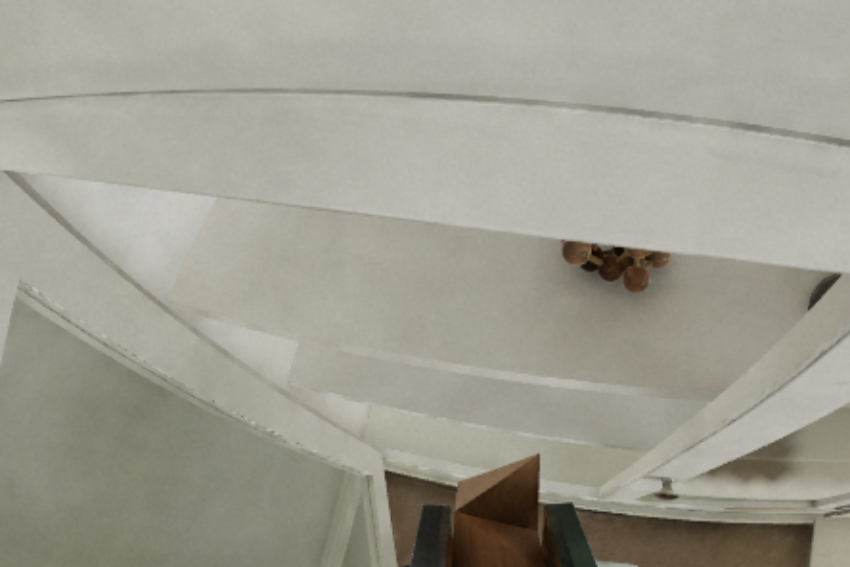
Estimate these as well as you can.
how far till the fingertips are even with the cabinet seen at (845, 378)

8.5 cm

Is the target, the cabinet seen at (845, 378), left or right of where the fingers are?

right

